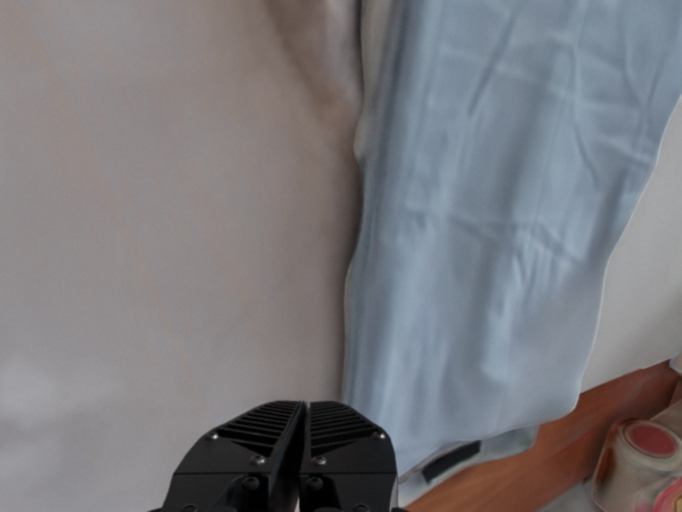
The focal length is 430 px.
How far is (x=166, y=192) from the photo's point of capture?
0.571 feet

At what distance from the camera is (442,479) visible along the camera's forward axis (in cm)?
34.3

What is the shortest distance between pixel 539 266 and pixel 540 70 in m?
0.118

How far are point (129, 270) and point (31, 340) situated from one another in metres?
0.045

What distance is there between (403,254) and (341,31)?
105mm

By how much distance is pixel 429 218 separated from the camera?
0.710ft

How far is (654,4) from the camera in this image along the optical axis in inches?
8.59

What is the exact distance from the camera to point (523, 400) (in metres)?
0.312

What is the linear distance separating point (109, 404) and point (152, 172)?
109 millimetres

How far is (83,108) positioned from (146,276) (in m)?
0.068

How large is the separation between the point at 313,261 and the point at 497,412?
0.181 m

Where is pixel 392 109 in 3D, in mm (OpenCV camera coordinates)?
(22, -63, 185)

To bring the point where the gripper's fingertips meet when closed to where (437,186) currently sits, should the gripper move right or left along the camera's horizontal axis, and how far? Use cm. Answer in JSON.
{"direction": "right", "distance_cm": 6.0}

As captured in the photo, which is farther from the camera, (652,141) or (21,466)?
(652,141)

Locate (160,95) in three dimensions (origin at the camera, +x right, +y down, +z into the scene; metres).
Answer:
(-0.067, -0.060, 0.160)

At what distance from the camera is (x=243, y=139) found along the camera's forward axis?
18.1 cm

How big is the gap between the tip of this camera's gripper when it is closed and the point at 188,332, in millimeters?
80

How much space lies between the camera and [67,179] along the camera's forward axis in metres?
0.156

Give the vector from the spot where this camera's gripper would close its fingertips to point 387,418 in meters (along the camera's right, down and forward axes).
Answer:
(0.041, 0.034, 0.104)

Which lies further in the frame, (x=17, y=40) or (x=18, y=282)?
(x=18, y=282)

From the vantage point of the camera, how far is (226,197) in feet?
0.611

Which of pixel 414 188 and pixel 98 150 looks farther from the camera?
pixel 414 188

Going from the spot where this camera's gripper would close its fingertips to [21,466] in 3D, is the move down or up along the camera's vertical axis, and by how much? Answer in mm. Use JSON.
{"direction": "down", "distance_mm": 26}

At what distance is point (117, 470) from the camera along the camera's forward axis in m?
0.211

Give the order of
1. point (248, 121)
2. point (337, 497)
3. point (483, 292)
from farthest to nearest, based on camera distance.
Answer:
point (483, 292) > point (248, 121) > point (337, 497)

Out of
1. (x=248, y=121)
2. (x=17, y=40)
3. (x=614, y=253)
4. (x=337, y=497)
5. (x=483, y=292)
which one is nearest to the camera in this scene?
(x=337, y=497)

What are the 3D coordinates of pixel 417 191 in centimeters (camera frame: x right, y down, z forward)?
(3.7, -3.1, 20.7)
